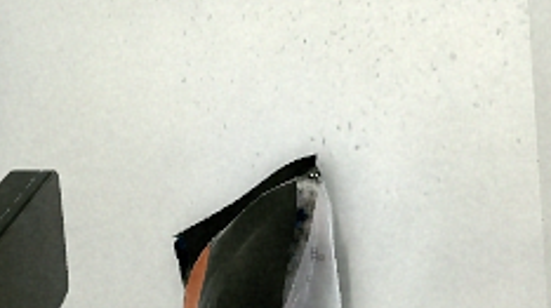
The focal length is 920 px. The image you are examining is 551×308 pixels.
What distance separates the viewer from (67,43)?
55.2 centimetres

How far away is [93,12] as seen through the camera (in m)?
0.538

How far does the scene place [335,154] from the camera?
437 mm

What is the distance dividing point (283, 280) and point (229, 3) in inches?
6.31

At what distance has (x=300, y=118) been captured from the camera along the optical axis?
449 mm

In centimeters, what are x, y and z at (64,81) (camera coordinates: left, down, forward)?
(12.5, -4.4, 55.3)

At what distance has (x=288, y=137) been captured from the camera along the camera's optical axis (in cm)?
45.3

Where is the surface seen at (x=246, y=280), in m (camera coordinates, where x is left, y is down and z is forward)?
(0.012, 0.055, 0.398)

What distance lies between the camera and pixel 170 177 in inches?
19.73

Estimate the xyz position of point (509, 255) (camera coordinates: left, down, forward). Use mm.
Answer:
(-99, 43, 384)

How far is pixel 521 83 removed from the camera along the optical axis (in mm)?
380

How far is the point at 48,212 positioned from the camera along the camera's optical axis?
0.138m

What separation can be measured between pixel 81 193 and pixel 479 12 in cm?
26.7

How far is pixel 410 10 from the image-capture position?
0.411 m
